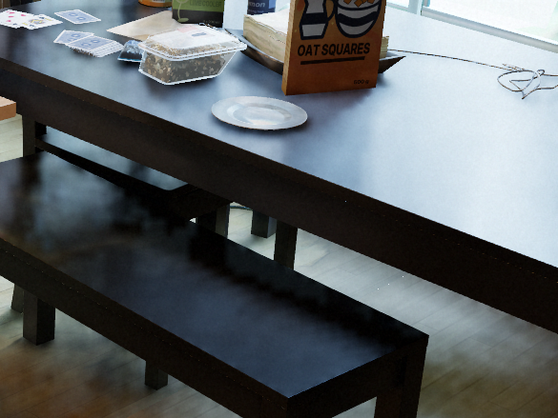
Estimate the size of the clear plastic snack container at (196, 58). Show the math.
Physical size ~ 19.6 cm
Edge pixels: (141, 61), (244, 43)
Size in the image = sqrt((244 - 141)**2 + (61 - 43)**2) = 105 px
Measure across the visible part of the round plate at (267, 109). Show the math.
Physical size ~ 16.8 cm
Edge pixels: (210, 110), (307, 115)
Size in the image = sqrt((307 - 210)**2 + (115 - 110)**2) = 97 px
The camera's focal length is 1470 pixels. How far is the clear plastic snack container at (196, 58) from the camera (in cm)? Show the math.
Depth = focal length * physical size / size in the image = 1470 * 19.6 / 105 = 274.4 cm
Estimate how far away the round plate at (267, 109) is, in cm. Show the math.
Depth = focal length * physical size / size in the image = 1470 * 16.8 / 97 = 254.6 cm
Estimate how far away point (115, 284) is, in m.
2.588
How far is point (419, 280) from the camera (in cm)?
373.5
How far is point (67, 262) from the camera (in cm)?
265.8
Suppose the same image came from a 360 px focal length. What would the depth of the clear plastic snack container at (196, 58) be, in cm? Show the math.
Depth = focal length * physical size / size in the image = 360 * 19.6 / 105 = 67.2 cm
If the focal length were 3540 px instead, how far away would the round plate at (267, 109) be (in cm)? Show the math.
Depth = focal length * physical size / size in the image = 3540 * 16.8 / 97 = 613.1 cm
